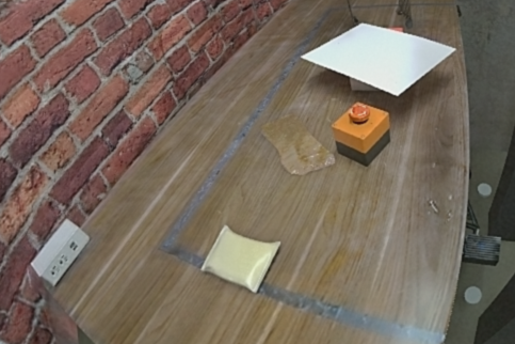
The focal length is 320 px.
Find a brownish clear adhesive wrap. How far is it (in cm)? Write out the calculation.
Position in the image: (285, 136)
Endpoints: (279, 156), (312, 135)
Apparent span = sqrt((312 - 279)**2 + (156 - 135)**2) = 39 px
True span ~ 7.8 cm
Depth = focal length * true span / apparent span = 320 * 7.8 / 39 = 64.0 cm
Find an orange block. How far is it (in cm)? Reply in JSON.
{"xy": [356, 125], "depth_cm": 50.3}
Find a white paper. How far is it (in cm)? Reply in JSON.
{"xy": [368, 44], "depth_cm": 65.9}
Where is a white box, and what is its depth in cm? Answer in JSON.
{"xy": [73, 240], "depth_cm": 56.6}
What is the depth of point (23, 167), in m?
0.551
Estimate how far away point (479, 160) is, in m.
1.367
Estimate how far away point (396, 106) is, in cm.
60.2
